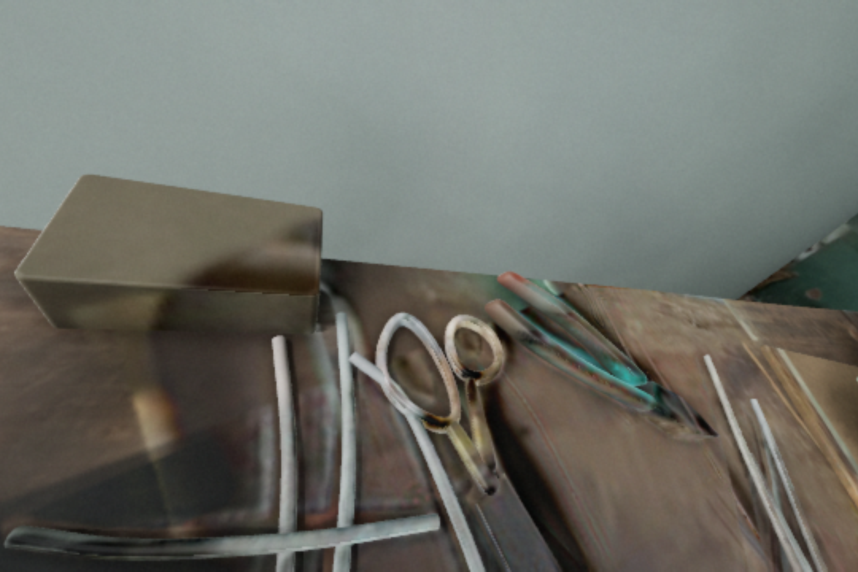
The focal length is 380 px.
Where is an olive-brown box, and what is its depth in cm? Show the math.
Location: (270, 275)
Endpoints: (166, 330), (170, 186)
Span in the image = √((170 - 166)² + (330 - 186)²) = 144 px
Real span ≈ 7.9 cm
Distance from the camera = focal length × real span / span in the image = 380 × 7.9 / 144 = 20.8 cm
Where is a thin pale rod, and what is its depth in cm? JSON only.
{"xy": [776, 523], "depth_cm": 24.2}
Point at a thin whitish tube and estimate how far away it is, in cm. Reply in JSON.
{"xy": [348, 391], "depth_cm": 20.5}
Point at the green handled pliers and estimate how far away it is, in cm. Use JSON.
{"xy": [642, 399], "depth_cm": 26.5}
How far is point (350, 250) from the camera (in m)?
1.229
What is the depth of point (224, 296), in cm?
18.6
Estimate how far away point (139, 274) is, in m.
0.172
